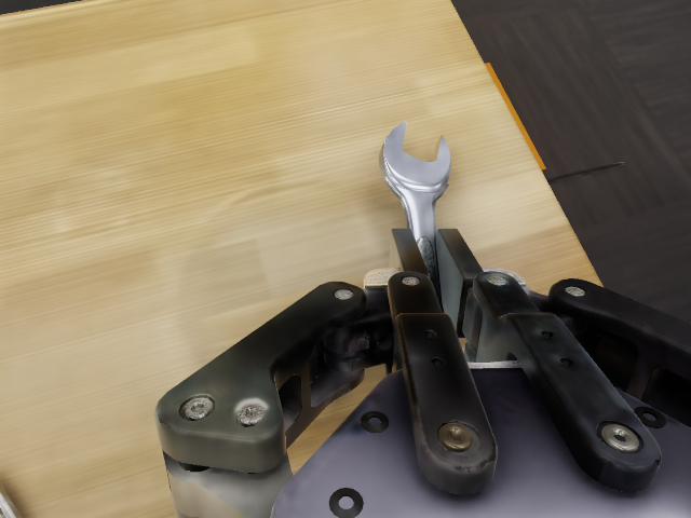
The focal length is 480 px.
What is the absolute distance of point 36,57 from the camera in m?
0.221

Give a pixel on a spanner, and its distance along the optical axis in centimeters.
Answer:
(410, 185), 17.7 centimeters

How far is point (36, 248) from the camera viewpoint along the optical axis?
0.185 metres

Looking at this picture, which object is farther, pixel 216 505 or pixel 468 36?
pixel 468 36

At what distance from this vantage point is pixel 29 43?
224mm

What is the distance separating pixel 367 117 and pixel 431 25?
2.60 inches

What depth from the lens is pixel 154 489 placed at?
0.510 ft

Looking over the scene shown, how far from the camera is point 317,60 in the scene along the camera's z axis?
0.227 meters

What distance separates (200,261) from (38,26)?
0.150 meters

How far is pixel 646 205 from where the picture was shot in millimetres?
1065

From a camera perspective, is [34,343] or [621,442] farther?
[34,343]

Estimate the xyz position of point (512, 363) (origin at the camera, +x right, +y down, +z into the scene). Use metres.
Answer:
(0.036, 0.022, 0.102)

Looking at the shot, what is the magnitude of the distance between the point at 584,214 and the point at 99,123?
41.53 inches

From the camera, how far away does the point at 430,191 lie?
179 mm

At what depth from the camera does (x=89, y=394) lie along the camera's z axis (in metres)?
0.166

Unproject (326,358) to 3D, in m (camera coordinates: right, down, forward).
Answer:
(-0.005, 0.027, 0.128)

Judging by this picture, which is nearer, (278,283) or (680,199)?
(278,283)

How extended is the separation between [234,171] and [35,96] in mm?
99
